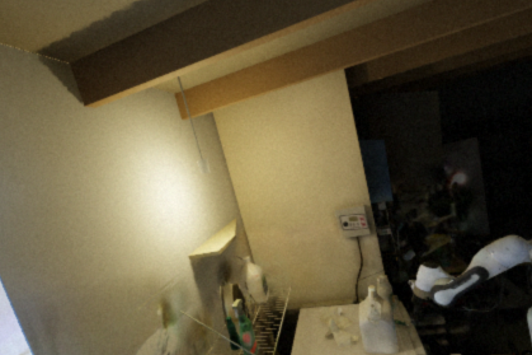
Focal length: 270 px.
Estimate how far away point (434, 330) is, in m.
2.071
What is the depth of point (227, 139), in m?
1.887
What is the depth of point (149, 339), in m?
0.953
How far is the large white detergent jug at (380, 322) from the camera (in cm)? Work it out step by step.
Real size ≈ 16.6 cm
Edges: (359, 325), (393, 321)
Size in pixels = √((393 - 359)² + (325 - 321)²) = 34 px
Depth = focal length × real size / size in pixels = 270 × 16.6 / 34 = 131.8 cm
